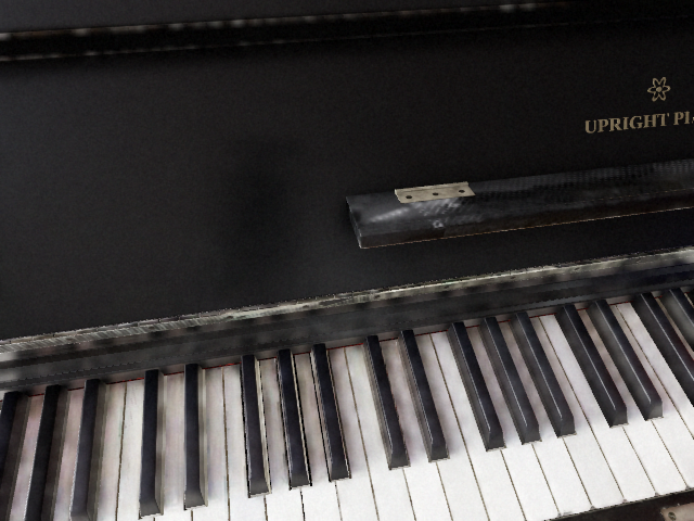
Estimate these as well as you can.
**Ranking the spot at (135,167) and the spot at (376,388) by distance from the camera, which comes out farther?**
The spot at (376,388) is the more distant one.

**The white piano key at (320,499) is how far from the camera?**
The white piano key at (320,499) sits about 32.9 cm away.

**Check: the spot at (639,99) nearer than 14 cm to camera? Reply YES or NO.**
NO

